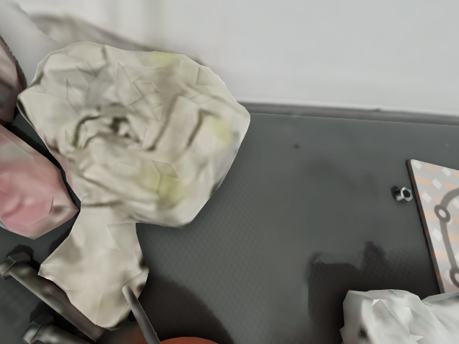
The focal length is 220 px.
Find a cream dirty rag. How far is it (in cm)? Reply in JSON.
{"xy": [149, 106], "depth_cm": 11.3}
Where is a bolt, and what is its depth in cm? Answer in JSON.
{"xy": [38, 333], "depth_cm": 10.2}
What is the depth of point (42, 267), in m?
0.10
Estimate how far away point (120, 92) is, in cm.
12.0
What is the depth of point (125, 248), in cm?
11.3
